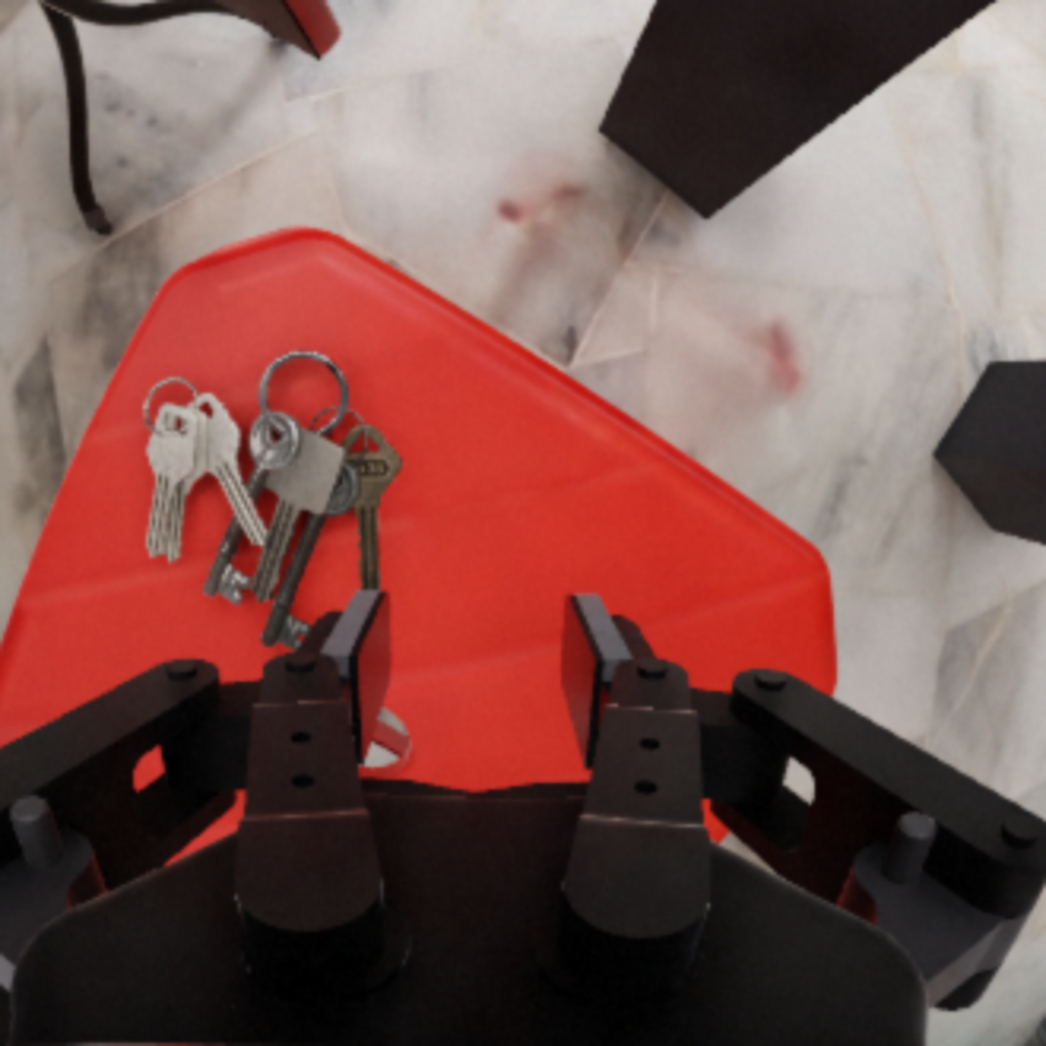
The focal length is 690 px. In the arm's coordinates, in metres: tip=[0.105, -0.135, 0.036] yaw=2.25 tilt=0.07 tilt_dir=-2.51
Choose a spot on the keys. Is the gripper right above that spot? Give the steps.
Keys: pixel (324, 467)
Spot straight below the gripper: (476, 568)
Error right in the image ≈ -0.045 m
Error up in the image ≈ 0.031 m
Image right, in the arm's axes = (cos(yaw), sin(yaw)) = (cos(2.25), sin(2.25)) = (-0.628, 0.778)
Image up, in the arm's axes = (-sin(yaw), cos(yaw)) = (-0.778, -0.628)
Move = error right * image right + error up * image up = -0.045 * (-0.628, 0.778) + 0.031 * (-0.778, -0.628) = (0.004, -0.054) m
Goal = tip + move = (0.105, -0.135) + (0.004, -0.054) = (0.109, -0.189) m
Length of the move = sqrt(0.004^2 + (-0.054)^2) = 0.054 m
Lined up (within 0.02 m)? 0.054 >= 0.02, so no
